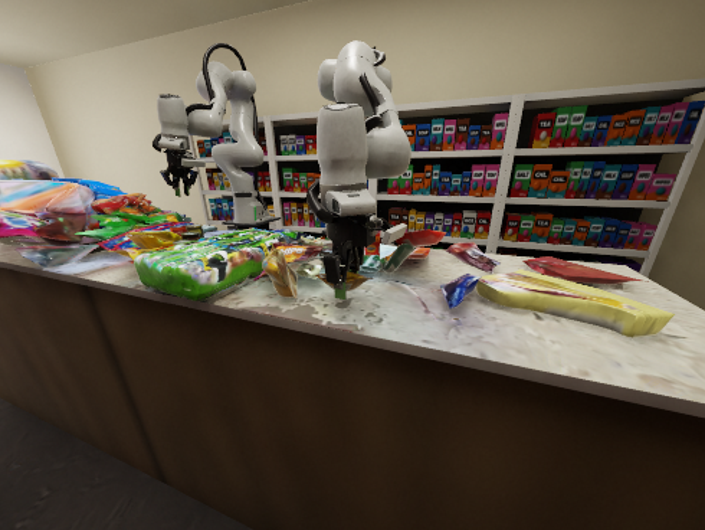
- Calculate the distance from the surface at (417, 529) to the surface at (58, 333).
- 54.9 inches
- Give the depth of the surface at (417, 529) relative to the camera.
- 26.0 inches
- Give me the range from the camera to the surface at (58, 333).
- 39.9 inches
